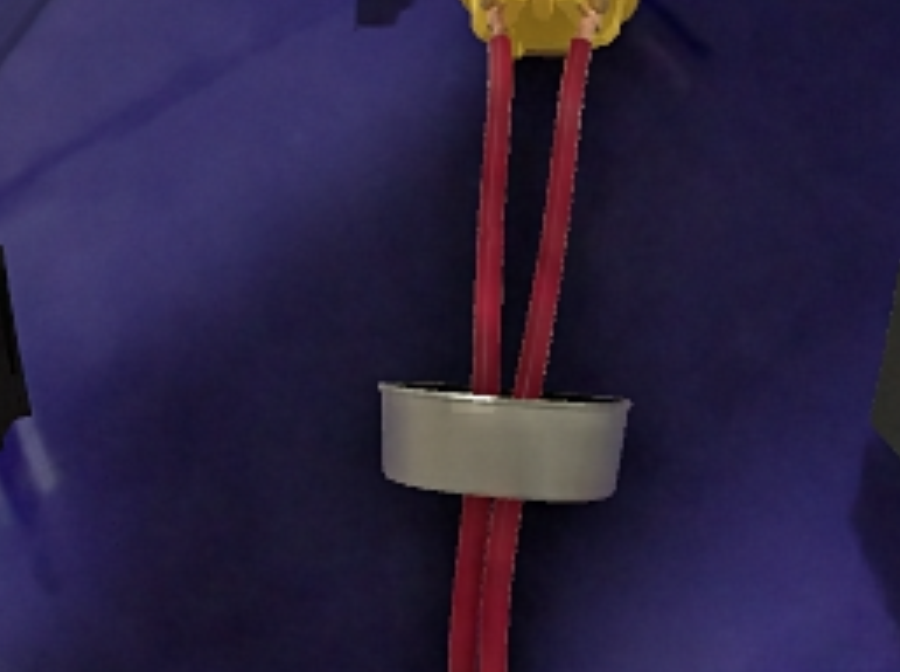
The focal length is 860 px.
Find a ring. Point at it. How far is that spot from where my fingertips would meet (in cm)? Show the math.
Where the fingertips would meet: pixel (455, 343), depth ≈ 8.2 cm
Ring: pixel (534, 432), depth ≈ 10.6 cm
Ahead = object depth - fingertip depth = 10.6 - 8.2 = 2.4 cm
Right of the fingertips ≈ 0.8 cm
Down from the fingertips ≈ 1.5 cm
Total distance = √(ahead² + right² + down²) = √(2.4² + 0.8² + 1.5²) = 2.9 cm
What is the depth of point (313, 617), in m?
0.120
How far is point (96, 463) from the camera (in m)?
0.133
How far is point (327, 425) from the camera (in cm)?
13.3
